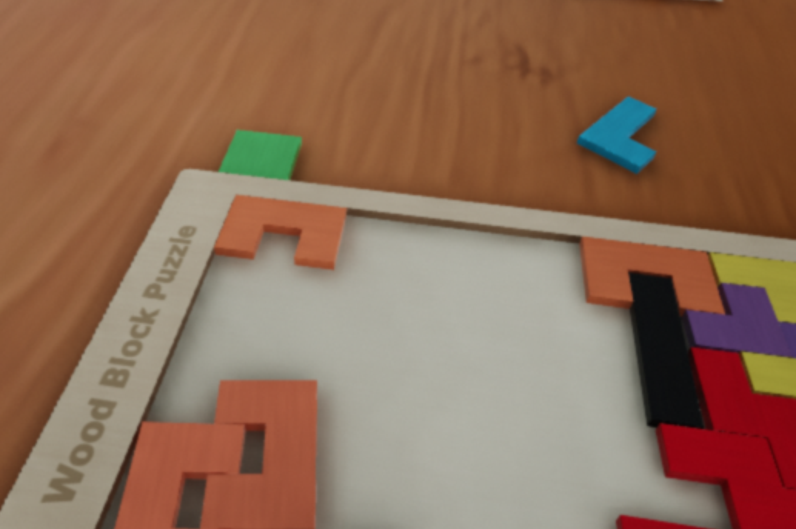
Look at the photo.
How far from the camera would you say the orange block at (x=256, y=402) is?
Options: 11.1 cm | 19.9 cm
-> 19.9 cm
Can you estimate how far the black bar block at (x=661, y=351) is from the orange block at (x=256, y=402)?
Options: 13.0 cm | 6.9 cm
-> 13.0 cm
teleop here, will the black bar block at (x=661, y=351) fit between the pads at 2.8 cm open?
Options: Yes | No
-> Yes
